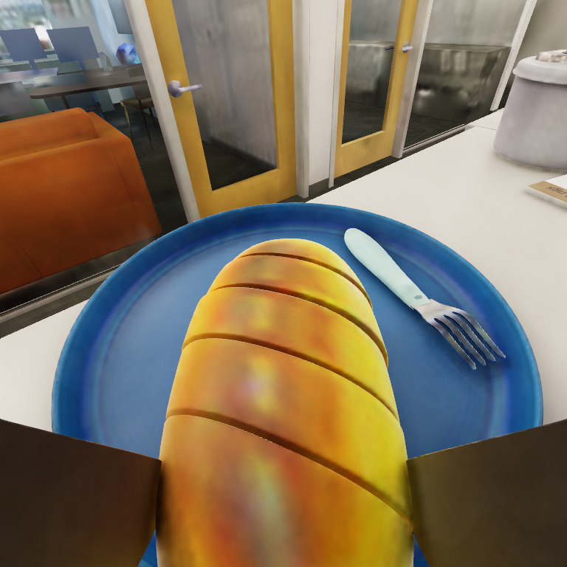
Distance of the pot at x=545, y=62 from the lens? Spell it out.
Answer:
three hundred twenty-two millimetres
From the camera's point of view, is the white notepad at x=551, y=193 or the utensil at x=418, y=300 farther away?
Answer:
the white notepad
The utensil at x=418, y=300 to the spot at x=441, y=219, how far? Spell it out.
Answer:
one hundred twenty-eight millimetres
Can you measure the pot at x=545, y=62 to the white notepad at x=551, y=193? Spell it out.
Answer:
one hundred forty-five millimetres
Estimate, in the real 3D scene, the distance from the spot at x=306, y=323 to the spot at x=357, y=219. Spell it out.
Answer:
one hundred eighty millimetres
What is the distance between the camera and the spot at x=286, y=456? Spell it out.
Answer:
seventy-one millimetres
